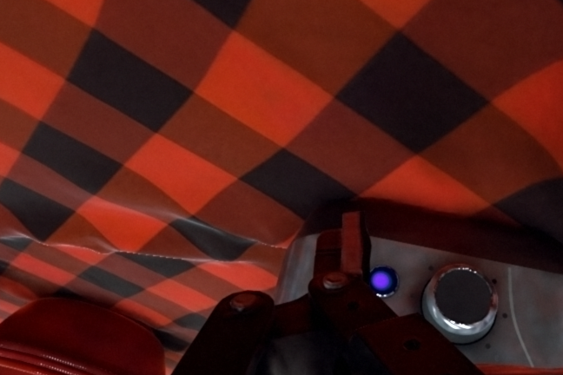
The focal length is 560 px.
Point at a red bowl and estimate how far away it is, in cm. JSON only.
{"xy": [38, 332], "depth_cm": 40.9}
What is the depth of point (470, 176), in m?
0.215
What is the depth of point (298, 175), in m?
0.241
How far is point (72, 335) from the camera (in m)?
0.412
